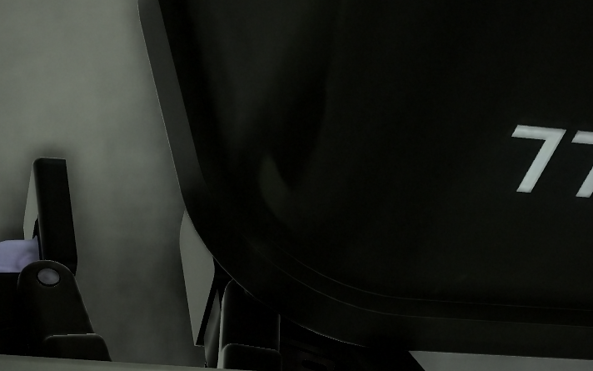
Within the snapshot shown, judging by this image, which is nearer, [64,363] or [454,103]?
[64,363]

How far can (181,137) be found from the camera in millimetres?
522

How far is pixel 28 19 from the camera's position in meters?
0.592

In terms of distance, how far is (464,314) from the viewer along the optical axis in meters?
0.509

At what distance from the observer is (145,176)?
1.887ft

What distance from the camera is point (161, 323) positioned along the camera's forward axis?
0.556m

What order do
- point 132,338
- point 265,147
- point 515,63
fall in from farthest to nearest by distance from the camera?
point 132,338, point 265,147, point 515,63

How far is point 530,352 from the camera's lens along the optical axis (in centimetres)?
52.2

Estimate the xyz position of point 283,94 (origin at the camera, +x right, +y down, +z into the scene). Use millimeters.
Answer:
(-3, -18, 490)

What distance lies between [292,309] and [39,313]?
51 millimetres

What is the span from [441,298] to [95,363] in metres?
0.151

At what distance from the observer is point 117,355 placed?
54.9cm

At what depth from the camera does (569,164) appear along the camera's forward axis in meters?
0.485

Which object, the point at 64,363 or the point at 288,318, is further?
the point at 288,318

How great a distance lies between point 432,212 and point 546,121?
30 millimetres

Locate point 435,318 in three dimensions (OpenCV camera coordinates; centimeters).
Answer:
(2.8, 2.7, 50.6)

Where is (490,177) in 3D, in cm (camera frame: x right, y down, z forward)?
(3.8, -0.1, 48.3)

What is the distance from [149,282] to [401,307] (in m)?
0.079

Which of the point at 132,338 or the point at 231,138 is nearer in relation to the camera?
the point at 231,138

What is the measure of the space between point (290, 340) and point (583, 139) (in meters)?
0.079

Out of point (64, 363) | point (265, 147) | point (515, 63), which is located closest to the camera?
point (64, 363)

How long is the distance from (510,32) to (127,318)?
0.139 metres

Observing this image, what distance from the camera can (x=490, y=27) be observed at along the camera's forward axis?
454 millimetres
